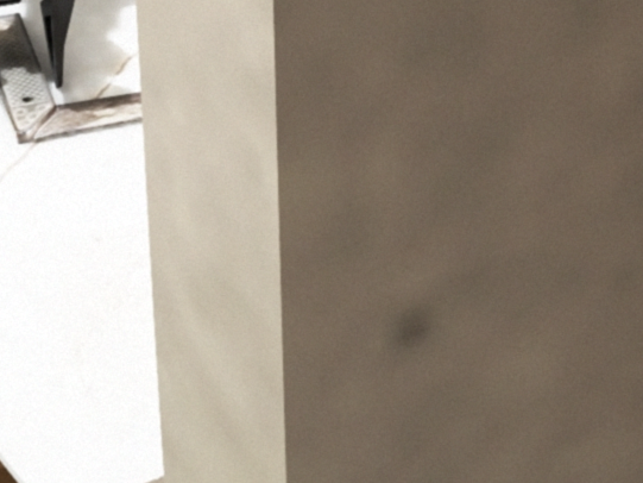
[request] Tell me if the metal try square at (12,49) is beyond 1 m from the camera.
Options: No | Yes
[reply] Yes
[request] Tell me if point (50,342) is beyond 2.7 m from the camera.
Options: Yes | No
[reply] No
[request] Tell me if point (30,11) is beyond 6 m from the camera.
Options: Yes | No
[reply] No
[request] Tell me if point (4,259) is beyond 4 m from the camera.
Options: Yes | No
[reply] No
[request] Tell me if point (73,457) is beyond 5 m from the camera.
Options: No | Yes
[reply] No
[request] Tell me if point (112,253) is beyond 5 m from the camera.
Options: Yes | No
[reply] No
